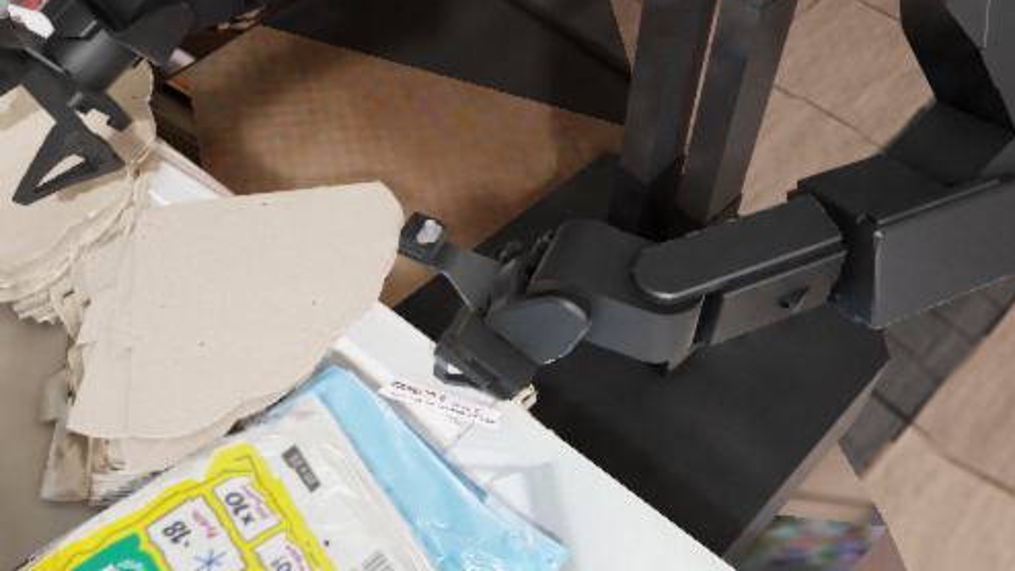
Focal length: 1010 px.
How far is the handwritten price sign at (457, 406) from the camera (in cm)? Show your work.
Actual size ≈ 10.5 cm
Opposite edges: (386, 385), (501, 419)
Apparent size = √((501 − 386)² + (419 − 385)²) = 120 px
Depth = focal length × actual size / apparent size = 1010 × 10.5 / 120 = 88.4 cm
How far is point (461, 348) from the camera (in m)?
0.709
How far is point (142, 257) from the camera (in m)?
0.826
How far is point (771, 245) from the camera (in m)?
0.675
